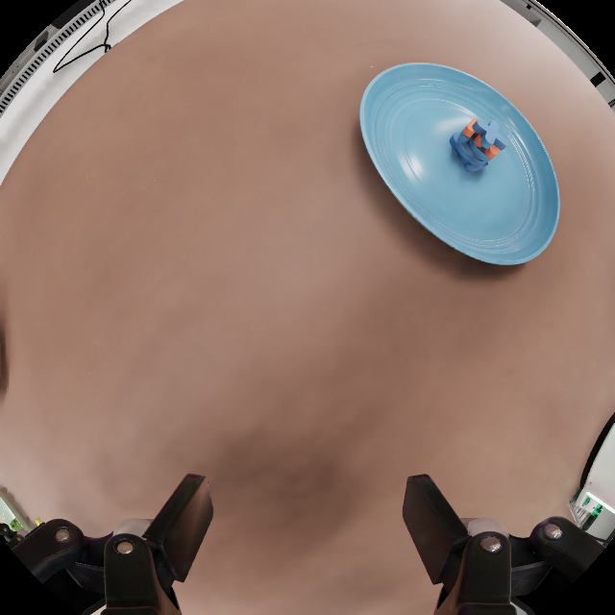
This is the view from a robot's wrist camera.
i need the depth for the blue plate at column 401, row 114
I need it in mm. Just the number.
173
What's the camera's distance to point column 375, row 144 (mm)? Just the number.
166
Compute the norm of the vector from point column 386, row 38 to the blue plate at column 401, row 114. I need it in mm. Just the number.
143
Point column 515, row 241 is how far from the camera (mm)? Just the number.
167
